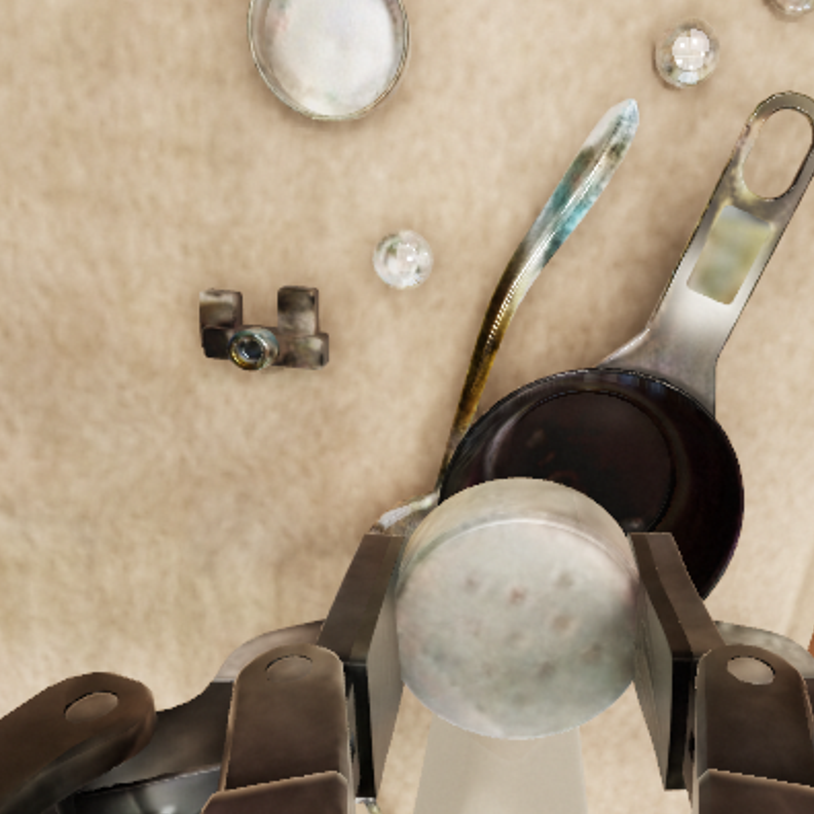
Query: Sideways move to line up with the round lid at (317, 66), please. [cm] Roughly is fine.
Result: 6 cm left, more or less.
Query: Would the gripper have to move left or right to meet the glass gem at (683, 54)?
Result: Right, as far as I can tell.
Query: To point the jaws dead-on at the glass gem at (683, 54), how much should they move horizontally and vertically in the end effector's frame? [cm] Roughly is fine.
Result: Shift 5 cm right and 10 cm up.
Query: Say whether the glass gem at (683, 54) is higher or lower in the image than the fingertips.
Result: In the image, the glass gem at (683, 54) appears higher than the fingertips.
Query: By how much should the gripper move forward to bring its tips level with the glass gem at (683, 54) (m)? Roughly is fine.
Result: Approx. 0.12 m.
